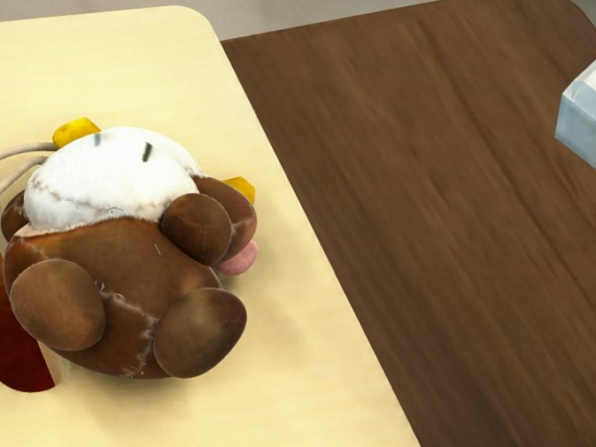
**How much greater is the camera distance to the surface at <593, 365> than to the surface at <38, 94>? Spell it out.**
One hundred thirty-nine millimetres

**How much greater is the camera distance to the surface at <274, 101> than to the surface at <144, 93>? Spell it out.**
One hundred seventy-one millimetres

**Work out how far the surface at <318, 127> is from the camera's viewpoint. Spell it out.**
Eight hundred thirty-three millimetres

